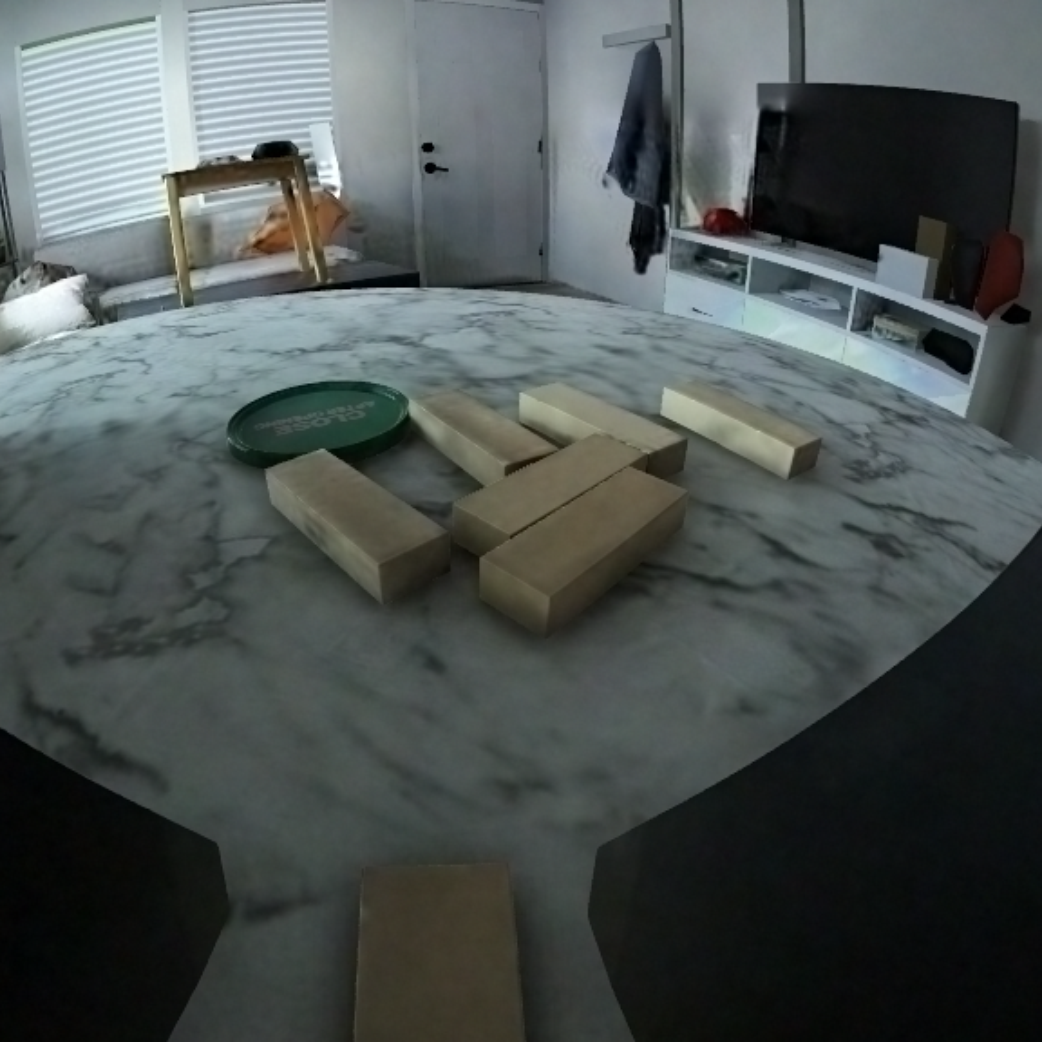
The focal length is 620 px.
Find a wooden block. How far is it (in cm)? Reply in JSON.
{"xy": [351, 538], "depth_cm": 17.6}
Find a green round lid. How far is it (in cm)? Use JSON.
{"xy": [293, 416], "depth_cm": 28.2}
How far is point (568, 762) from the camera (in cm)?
12.5
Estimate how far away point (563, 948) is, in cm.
9.0
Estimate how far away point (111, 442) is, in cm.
28.5
